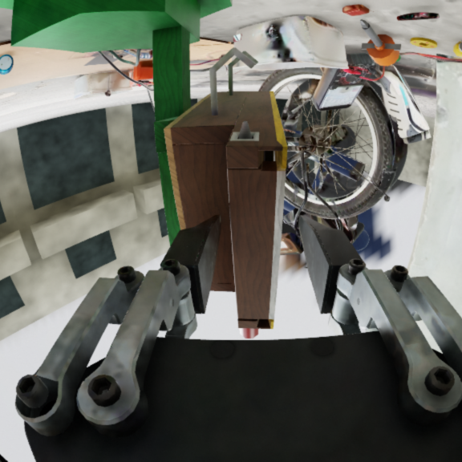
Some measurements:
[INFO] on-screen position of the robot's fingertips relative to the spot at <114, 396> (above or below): above
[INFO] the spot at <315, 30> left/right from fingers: 7.8 centimetres right
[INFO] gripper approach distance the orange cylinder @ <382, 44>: 25.8 centimetres
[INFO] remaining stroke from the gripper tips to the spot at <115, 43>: 9.6 centimetres
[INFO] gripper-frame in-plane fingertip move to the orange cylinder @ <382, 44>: 18.6 centimetres right, 17.7 centimetres up
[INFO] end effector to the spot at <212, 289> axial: 4.1 centimetres
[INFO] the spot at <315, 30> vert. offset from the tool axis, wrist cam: 17.6 centimetres up
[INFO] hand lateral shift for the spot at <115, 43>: 12.4 centimetres left
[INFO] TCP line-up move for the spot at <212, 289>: 3.7 centimetres left, 7.8 centimetres down
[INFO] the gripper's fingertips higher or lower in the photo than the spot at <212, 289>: higher
